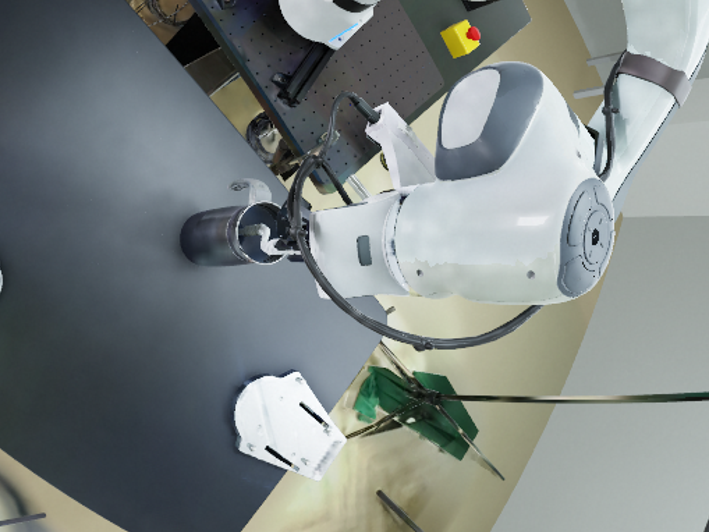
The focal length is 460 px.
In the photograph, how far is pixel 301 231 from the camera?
11.67 inches

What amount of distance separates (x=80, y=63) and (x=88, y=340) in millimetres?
457

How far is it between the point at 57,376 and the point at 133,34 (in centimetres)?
58.9

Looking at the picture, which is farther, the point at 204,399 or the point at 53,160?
the point at 204,399

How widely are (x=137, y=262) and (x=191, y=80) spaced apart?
33.5 cm

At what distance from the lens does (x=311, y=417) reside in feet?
2.919

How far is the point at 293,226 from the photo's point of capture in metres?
0.308

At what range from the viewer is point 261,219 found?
67.5 cm

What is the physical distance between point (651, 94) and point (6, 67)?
2.756ft

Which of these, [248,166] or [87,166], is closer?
[87,166]

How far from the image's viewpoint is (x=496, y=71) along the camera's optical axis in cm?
28.9

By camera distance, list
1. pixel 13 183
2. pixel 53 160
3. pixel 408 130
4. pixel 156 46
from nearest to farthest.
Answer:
pixel 408 130
pixel 13 183
pixel 53 160
pixel 156 46

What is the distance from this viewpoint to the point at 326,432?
35.34 inches

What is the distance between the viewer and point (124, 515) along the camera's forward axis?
0.668m

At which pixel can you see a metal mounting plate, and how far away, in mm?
(300, 439), 874 mm

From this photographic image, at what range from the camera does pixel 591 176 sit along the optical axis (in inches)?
9.53

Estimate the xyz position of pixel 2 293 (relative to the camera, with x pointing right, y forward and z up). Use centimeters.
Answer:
(-53.0, 55.7, -3.6)

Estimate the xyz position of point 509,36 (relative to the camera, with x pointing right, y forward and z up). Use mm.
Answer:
(508, 1326, 742)
